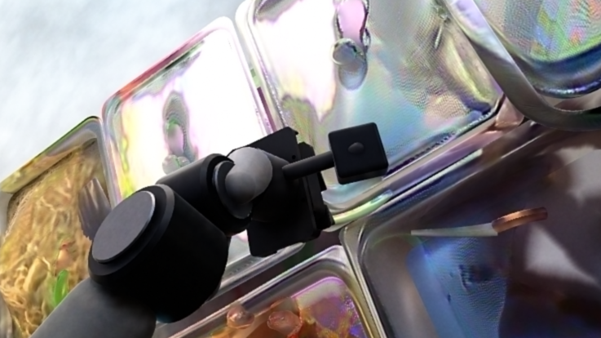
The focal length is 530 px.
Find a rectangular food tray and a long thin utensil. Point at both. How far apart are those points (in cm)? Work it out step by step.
Rectangular food tray: at (224, 26), depth: about 75.8 cm
Long thin utensil: at (519, 217), depth: about 53.8 cm
Difference in the image plane: about 40.4 cm
Depth difference = 75.8 - 53.8 = 22.0 cm
Distance = sqrt(difference in the image plane^2 + depth difference^2) = sqrt(40.4^2 + 22.0^2) = 46.0 cm
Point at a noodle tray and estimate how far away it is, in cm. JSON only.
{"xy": [89, 128], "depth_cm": 82.9}
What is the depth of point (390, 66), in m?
0.601
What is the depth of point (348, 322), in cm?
56.7
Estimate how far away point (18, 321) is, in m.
0.773
